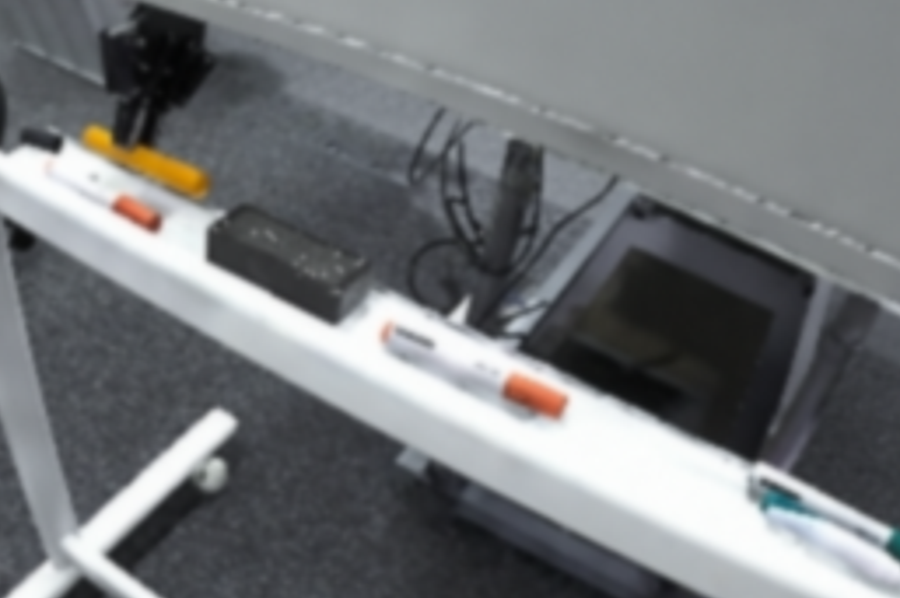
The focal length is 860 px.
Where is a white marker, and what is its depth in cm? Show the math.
Position in the image: (442, 361)
Endpoints: (382, 329), (507, 384)
Size in pixels = sqrt((507 - 382)^2 + (384 - 329)^2) = 137 px
Physical size: about 9.4 cm
Depth = focal length * physical size / size in pixels = 860 * 9.4 / 137 = 59.0 cm
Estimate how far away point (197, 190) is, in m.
0.661
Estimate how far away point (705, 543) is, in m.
0.481
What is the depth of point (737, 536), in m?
0.479
